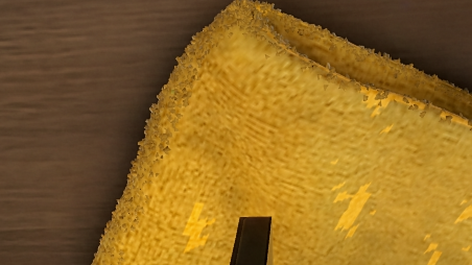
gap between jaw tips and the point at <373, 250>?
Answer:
~5.0 centimeters
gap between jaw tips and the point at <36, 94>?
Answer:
~13.2 centimeters
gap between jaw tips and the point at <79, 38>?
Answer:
~12.3 centimeters
